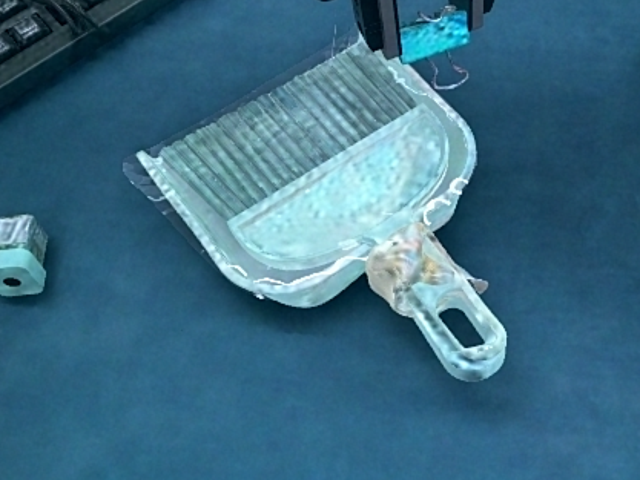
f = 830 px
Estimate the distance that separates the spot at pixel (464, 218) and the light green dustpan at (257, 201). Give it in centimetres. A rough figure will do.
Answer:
10 cm
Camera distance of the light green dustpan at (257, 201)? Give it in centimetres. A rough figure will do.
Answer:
39 cm
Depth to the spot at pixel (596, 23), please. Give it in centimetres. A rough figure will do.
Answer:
46 cm
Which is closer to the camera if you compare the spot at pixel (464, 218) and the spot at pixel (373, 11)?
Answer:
the spot at pixel (373, 11)
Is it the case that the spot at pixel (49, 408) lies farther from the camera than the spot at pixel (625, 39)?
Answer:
no
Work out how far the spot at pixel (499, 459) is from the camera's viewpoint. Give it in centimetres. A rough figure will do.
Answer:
36 cm
